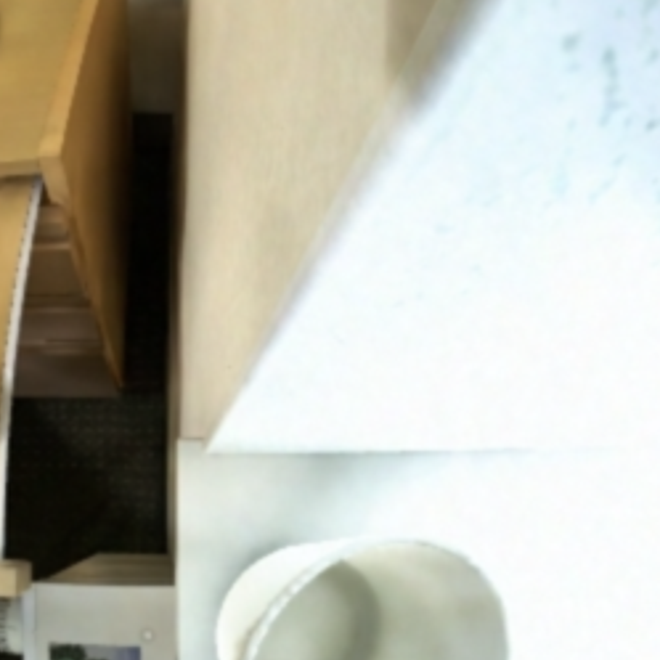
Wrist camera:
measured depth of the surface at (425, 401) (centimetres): 14.6
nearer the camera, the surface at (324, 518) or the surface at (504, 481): surface at (324, 518)
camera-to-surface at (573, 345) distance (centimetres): 10.5
